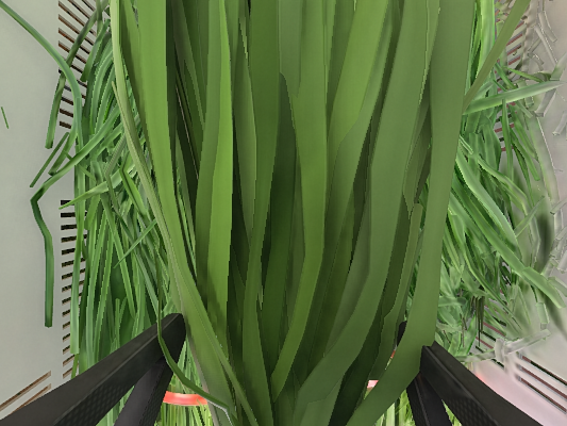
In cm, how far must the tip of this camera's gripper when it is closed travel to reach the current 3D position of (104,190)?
16.8

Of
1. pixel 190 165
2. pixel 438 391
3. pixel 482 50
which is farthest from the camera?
pixel 482 50

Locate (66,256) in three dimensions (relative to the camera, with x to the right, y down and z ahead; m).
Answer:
(-0.192, 0.039, 0.207)

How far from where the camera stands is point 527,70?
0.19 m

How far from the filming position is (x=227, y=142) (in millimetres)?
68

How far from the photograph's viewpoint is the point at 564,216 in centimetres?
16.4

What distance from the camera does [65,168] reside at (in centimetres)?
17.7

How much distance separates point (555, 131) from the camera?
162 mm

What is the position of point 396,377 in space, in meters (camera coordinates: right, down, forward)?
(0.041, 0.059, 0.077)

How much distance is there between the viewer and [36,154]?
183 millimetres

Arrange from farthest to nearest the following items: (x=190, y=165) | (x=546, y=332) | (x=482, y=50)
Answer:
(x=482, y=50), (x=546, y=332), (x=190, y=165)

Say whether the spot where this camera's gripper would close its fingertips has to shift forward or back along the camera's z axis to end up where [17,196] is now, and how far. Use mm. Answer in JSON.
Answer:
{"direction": "forward", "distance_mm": 77}

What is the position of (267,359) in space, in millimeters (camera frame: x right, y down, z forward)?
(-6, 56, 84)

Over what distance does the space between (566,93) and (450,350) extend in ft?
0.81

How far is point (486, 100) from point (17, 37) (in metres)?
0.34

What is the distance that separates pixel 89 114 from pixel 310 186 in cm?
22.0

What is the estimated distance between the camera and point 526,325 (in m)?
0.19

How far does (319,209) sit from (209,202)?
0.04 metres

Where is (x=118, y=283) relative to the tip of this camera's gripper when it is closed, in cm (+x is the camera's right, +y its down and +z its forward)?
(-14.9, 1.4, 11.0)

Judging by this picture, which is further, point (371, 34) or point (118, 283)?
point (118, 283)

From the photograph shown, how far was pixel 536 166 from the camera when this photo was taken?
18.4 centimetres

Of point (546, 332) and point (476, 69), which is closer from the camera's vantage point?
point (546, 332)

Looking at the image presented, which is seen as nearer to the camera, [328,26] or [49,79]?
[328,26]

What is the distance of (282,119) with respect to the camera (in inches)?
2.79

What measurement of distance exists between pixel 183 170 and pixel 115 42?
5.2cm

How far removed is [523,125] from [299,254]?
0.27 metres

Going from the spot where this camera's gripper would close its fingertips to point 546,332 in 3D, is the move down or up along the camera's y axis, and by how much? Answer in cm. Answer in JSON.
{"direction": "down", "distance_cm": 4.6}
